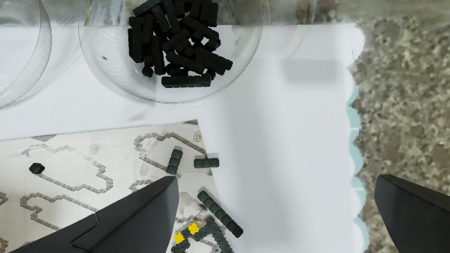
[request] Give me the fingertip distance to the spot at pixel column 408, row 136. Measure in centimeters.
[reply] roughly 23.4 cm
[request] Tell me the sideways distance I'd have to cover to line up with the spot at pixel column 401, row 114. Measure in centimeters.
[reply] right: 14.2 cm
[request] Along the viewing direction, how far away is the spot at pixel column 401, row 114? Measure in centimeters.
[reply] roughly 29.4 cm
